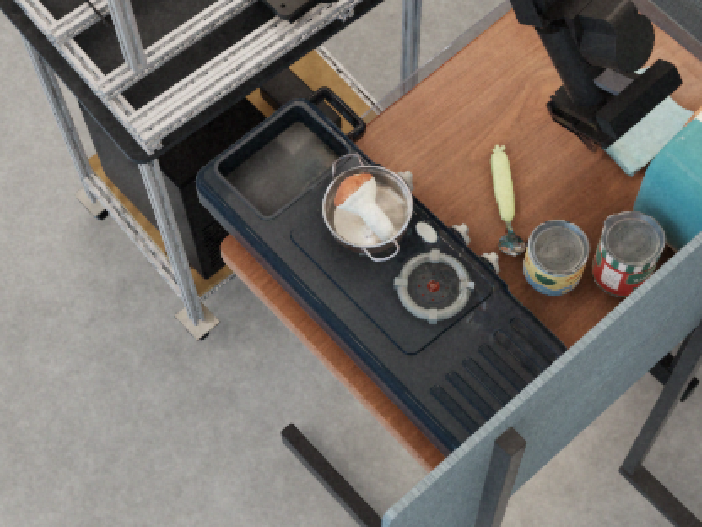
Judging from the image, how far is the spoon at (507, 208) from the spot at pixel (41, 32)? Round it. Say it as you would aloud. two feet
Is the spot at pixel (41, 32) at a shallower depth than the spot at pixel (493, 345)? Return a boolean. false
For the log: distance between the spot at pixel (606, 355) and the spot at pixel (355, 365)? Round it. Say it as you would aloud. one foot
The spot at pixel (431, 195) is how far from the camera? Round it. Say it as you would aloud. five feet
Say the depth of the tomato can at (613, 269). Round it. Say it as you would aloud. five feet
